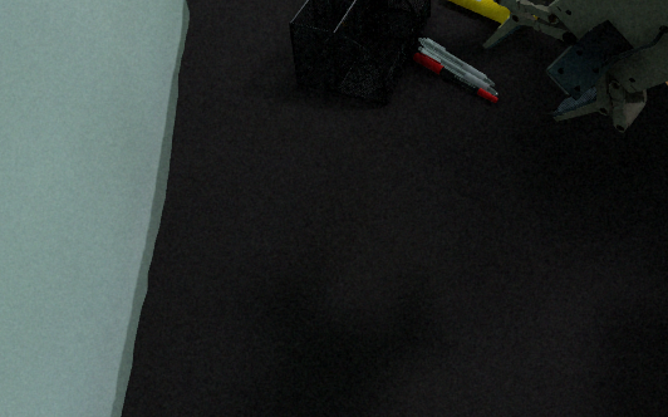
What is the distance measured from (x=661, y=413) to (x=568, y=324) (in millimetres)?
107

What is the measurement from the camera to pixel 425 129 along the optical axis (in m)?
0.703

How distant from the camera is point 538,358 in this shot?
517 millimetres

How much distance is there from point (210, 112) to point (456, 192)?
34.5 centimetres

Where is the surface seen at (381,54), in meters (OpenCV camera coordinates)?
(0.070, -0.230, 0.799)

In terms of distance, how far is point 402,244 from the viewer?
0.603m

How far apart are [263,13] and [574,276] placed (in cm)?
61.8

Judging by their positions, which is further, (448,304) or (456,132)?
(456,132)

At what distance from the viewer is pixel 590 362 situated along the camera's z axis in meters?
0.511

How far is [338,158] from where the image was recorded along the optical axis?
26.84 inches

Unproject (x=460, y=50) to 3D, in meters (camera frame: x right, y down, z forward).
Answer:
(0.190, -0.237, 0.796)

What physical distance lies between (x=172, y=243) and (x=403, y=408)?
0.304 meters

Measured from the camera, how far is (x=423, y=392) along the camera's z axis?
0.508 metres

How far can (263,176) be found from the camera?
67.2 cm

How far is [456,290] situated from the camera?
22.25 inches

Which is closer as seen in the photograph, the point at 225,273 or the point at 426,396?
the point at 426,396

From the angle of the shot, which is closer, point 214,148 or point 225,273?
point 225,273
